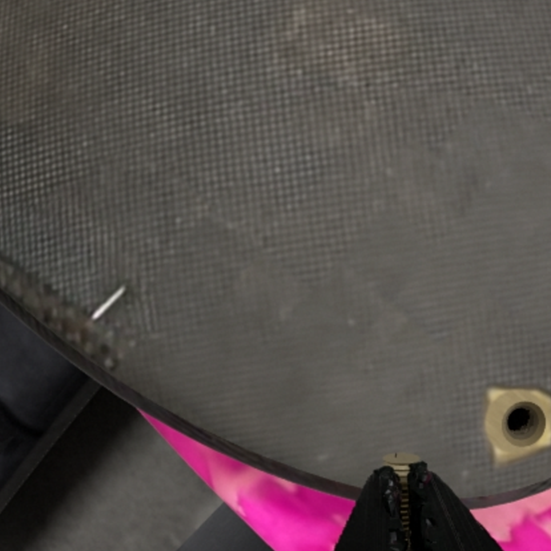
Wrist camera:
**What depth would a depth sensor at the camera report for the spot at pixel (317,535) in centimetres? Number only.**
19.7

**Along the viewing direction, how far away is the spot at pixel (214,266) in centimetres? Number only.**
13.3

**Which is at a greater distance from the camera, the spot at pixel (446,234) or the spot at pixel (373,518)?**
spot at pixel (446,234)

